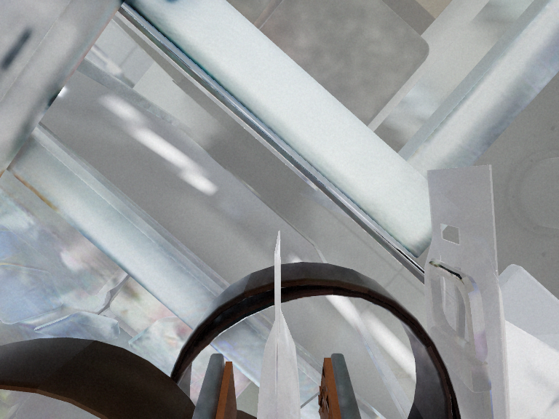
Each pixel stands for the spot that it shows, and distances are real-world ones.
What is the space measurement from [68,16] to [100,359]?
5.73 inches

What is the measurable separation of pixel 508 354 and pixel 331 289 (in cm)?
11.3

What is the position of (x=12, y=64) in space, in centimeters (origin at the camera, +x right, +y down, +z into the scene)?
(-10.5, -5.7, 12.2)

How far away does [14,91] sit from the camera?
136 millimetres

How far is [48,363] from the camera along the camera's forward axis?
118 mm

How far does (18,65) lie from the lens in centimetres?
12.5

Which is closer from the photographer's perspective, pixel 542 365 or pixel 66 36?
pixel 66 36

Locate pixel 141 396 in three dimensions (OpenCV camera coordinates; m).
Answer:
(-0.054, 0.072, 0.121)

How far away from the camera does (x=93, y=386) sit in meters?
0.11

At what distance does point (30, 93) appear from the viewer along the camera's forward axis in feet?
0.47

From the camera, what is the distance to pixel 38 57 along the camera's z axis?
0.442 ft

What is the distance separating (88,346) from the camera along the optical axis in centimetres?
13.2

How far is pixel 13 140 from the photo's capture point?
6.04 inches

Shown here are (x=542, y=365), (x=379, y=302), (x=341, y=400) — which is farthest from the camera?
(x=542, y=365)

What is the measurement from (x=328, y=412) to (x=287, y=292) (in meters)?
0.06

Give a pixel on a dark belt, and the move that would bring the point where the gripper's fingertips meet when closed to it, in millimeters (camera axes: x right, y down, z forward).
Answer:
(455, 311), offset (78, -11, 37)
